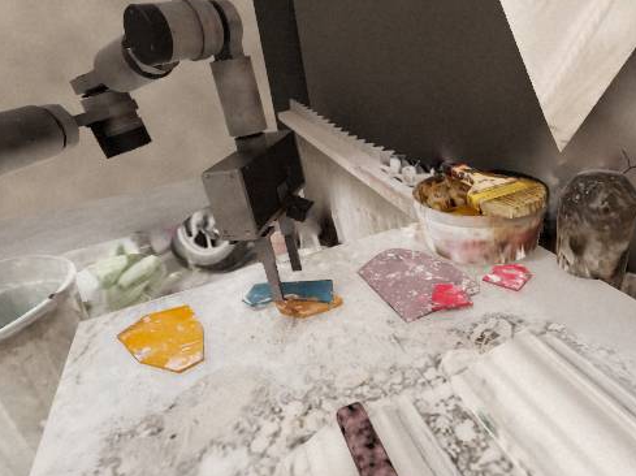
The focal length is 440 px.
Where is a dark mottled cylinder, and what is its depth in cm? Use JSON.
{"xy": [605, 215], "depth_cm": 50.8}
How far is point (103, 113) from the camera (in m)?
0.591
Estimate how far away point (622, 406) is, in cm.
36.4
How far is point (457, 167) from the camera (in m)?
0.707
